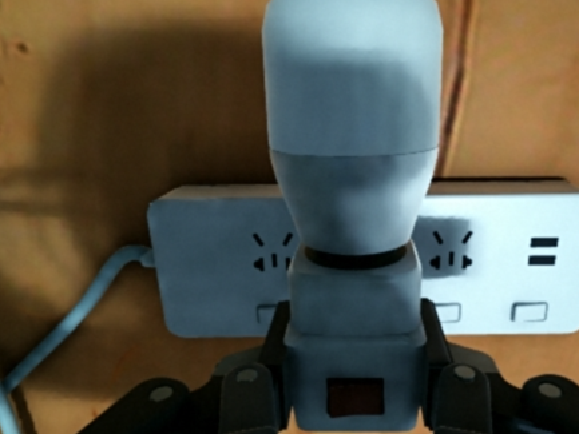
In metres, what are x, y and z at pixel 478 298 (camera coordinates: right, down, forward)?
(0.091, 0.039, 0.194)

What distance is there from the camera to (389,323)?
114mm

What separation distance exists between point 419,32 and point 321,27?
0.02m

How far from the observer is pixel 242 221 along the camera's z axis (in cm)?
20.1

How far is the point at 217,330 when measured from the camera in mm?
220

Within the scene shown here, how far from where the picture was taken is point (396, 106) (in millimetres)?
96

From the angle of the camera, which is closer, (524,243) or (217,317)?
(524,243)

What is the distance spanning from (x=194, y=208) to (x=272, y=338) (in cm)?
9.5

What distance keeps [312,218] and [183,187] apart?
12.7cm

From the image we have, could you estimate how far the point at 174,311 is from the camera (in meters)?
0.22

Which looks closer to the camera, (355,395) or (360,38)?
(360,38)

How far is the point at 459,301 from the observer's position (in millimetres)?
196

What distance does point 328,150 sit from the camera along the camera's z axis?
10.0 cm

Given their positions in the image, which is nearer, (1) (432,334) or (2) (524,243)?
(1) (432,334)

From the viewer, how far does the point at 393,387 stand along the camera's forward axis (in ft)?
0.38

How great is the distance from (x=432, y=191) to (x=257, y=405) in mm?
131

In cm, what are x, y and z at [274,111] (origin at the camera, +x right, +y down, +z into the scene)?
(-0.3, -2.6, 10.9)
